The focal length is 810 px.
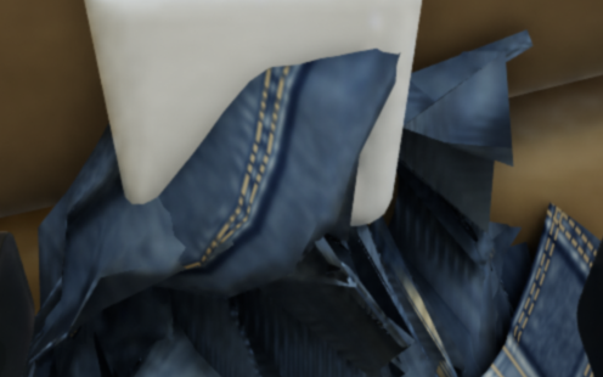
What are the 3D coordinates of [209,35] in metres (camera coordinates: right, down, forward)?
(-0.016, -0.026, 0.138)

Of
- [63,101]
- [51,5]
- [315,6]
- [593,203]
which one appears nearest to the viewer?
[315,6]

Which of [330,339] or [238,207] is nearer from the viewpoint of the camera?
[238,207]

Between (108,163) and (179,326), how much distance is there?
0.070 meters

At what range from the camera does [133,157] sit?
0.521 ft

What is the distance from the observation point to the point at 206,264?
15.9cm

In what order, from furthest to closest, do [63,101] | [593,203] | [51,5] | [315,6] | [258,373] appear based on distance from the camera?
[593,203] → [258,373] → [63,101] → [51,5] → [315,6]

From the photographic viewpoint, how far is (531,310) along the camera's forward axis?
0.218 metres

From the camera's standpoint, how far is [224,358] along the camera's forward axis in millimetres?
212

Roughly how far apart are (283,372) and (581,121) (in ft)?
0.348

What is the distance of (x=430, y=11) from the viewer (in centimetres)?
17.8

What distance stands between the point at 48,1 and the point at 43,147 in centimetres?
4.8

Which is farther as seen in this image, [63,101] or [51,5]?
[63,101]

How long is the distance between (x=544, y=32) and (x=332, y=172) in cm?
7.6

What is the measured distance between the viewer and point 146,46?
138 mm

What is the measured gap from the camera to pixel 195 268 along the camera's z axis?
162mm

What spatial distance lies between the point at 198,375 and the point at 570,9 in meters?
0.130

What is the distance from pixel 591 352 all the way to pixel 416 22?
6.3 centimetres

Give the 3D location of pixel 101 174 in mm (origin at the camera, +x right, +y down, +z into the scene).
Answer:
(-42, -3, 167)

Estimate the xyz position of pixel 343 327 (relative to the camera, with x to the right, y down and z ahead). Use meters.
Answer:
(0.009, 0.030, 0.178)

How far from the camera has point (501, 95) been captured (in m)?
0.176

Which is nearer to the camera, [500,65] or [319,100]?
[319,100]

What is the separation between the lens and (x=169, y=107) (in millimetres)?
149
